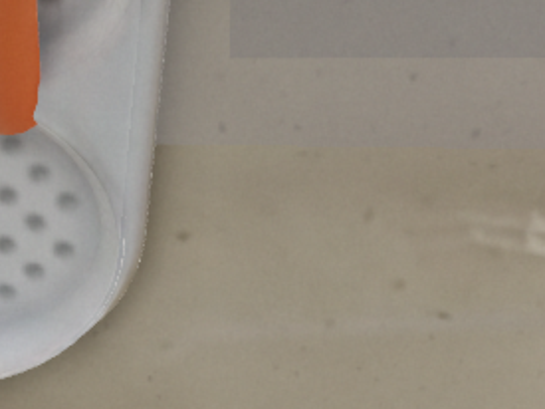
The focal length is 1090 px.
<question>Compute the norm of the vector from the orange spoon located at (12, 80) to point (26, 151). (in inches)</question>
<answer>1.1 inches</answer>
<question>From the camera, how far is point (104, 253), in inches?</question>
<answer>12.9 inches</answer>
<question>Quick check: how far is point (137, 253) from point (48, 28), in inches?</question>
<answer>3.0 inches</answer>
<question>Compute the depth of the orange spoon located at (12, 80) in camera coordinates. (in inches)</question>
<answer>11.4 inches</answer>
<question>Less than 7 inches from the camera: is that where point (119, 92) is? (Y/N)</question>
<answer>N</answer>
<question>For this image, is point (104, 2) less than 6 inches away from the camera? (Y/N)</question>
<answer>N</answer>
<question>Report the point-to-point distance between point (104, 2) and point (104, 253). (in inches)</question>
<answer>3.1 inches</answer>
